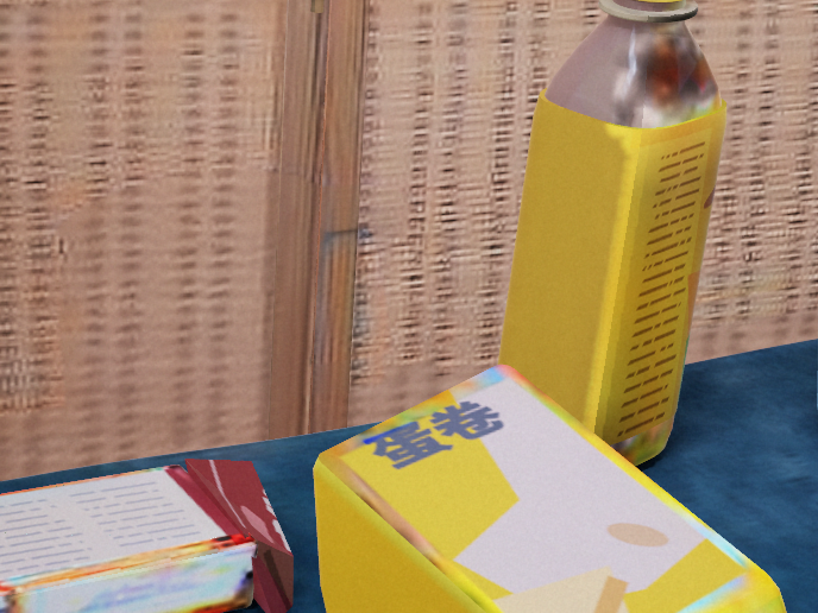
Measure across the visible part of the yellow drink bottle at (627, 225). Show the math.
Real span ≈ 7.0 cm
Opposite edges: (520, 207), (706, 239)
Apparent span = sqrt((706 - 520)^2 + (239 - 207)^2) = 189 px
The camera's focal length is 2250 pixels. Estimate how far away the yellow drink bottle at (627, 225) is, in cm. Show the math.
Distance from the camera = focal length * real span / apparent span = 2250 * 7.0 / 189 = 83.3 cm
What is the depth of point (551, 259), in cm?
82.5
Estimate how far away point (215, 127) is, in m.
1.444
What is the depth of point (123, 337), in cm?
147.5
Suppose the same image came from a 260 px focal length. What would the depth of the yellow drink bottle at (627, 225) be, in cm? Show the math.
Distance from the camera = focal length * real span / apparent span = 260 * 7.0 / 189 = 9.6 cm
